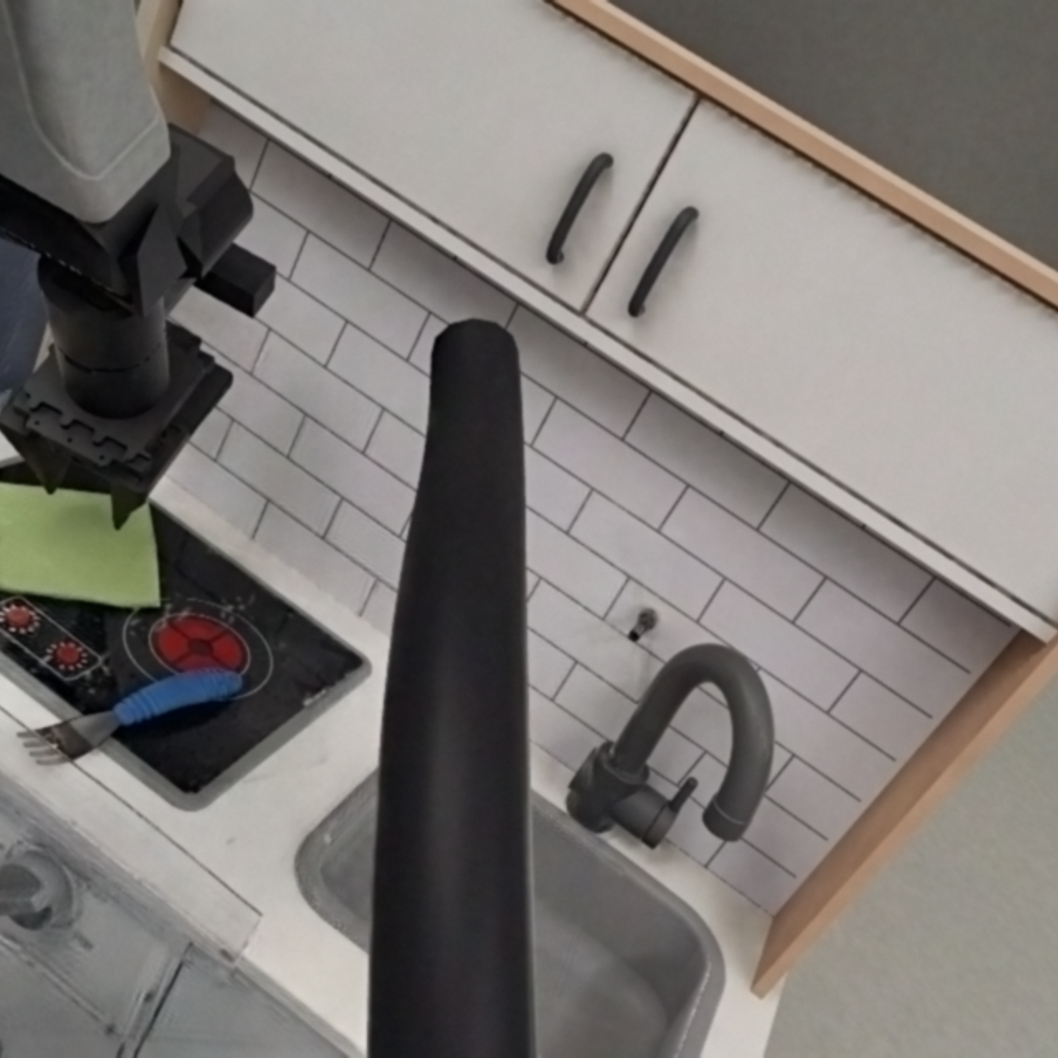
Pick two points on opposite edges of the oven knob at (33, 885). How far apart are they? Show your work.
Physical size ≈ 4.1 cm
Edges: (16, 923), (49, 854)
Apparent size = √((49 - 16)² + (923 - 854)²) = 76 px
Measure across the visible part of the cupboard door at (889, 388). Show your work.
Physical size ≈ 12.6 cm
Edges: (835, 479), (969, 258)
Apparent size = √((969 - 835)² + (479 - 258)²) = 258 px
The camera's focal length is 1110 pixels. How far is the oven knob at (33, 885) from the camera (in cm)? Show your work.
Distance = focal length × physical size / apparent size = 1110 × 4.1 / 76 = 59.9 cm
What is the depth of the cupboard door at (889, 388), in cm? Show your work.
Distance = focal length × physical size / apparent size = 1110 × 12.6 / 258 = 54.2 cm
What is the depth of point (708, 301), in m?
0.577
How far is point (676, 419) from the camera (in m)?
0.667
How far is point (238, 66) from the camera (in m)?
0.634
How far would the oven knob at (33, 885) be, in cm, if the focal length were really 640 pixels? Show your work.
Distance = focal length × physical size / apparent size = 640 × 4.1 / 76 = 34.5 cm
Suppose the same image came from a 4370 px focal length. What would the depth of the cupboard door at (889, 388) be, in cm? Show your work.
Distance = focal length × physical size / apparent size = 4370 × 12.6 / 258 = 213.4 cm
